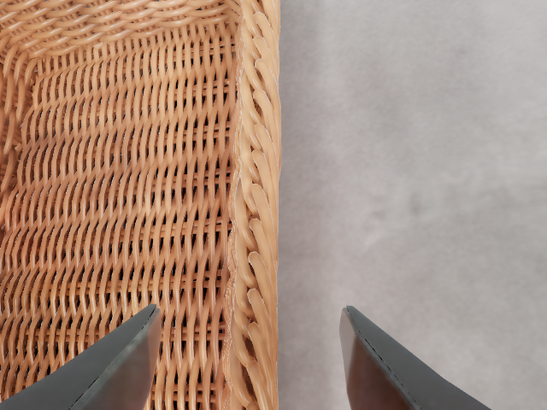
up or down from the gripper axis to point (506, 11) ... up
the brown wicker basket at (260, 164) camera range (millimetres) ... 145
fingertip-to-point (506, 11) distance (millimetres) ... 178
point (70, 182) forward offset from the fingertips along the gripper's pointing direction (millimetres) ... 117
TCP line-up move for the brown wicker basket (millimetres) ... right by 3, up by 37
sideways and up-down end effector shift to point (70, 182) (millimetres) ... left by 90, up by 4
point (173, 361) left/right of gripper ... left
